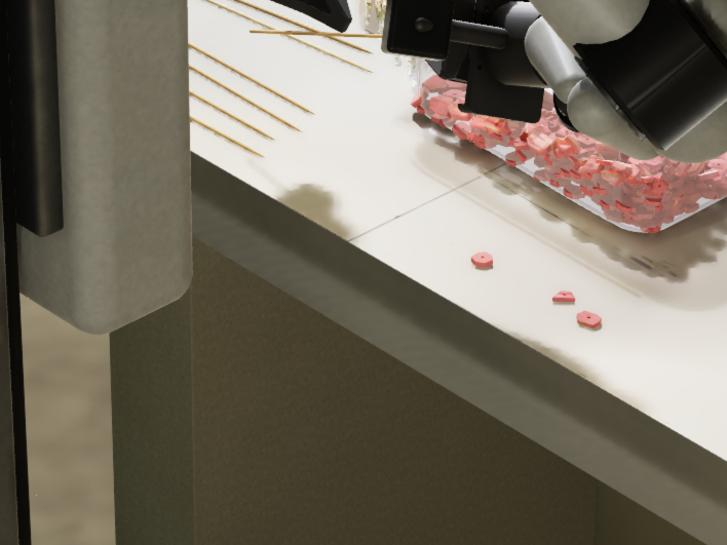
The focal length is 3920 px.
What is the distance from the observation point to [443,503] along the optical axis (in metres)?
3.361

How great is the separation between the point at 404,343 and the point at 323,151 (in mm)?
185

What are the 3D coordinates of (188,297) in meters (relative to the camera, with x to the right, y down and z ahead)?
(-0.135, 0.019, 3.019)

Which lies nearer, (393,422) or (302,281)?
(302,281)

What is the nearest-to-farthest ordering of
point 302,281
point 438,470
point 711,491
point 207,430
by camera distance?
point 711,491 → point 302,281 → point 207,430 → point 438,470

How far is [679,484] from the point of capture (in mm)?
2591

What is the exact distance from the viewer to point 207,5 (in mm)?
3056

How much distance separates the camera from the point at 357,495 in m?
3.271

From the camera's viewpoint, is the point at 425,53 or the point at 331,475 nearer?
the point at 425,53

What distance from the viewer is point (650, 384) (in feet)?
8.587

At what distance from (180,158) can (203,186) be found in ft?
1.538

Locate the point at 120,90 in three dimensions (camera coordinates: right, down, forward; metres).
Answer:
(-0.145, -0.109, 2.345)

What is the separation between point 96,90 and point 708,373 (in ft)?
1.706

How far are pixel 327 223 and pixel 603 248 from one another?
7.77 inches

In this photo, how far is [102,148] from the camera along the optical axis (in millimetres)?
2357

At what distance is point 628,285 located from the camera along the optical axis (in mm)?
2720

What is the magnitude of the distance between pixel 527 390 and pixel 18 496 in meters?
0.382

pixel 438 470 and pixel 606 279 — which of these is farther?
pixel 438 470

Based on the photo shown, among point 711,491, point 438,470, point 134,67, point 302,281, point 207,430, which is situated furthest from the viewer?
point 438,470

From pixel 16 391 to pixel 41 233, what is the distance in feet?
0.396

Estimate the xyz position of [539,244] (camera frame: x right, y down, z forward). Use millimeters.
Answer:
(124, -20, 2764)

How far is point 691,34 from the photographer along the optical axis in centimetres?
219.6

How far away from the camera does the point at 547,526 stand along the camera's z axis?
3488 mm
